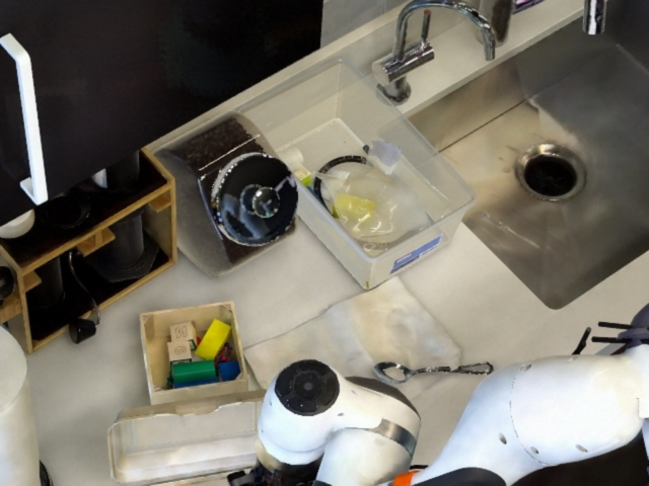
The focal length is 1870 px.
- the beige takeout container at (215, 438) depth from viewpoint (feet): 8
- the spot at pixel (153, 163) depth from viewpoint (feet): 8
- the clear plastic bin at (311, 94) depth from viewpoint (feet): 9
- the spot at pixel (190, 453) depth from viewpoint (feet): 8
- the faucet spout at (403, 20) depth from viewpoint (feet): 9
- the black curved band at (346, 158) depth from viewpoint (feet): 9
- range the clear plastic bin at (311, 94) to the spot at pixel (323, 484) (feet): 3
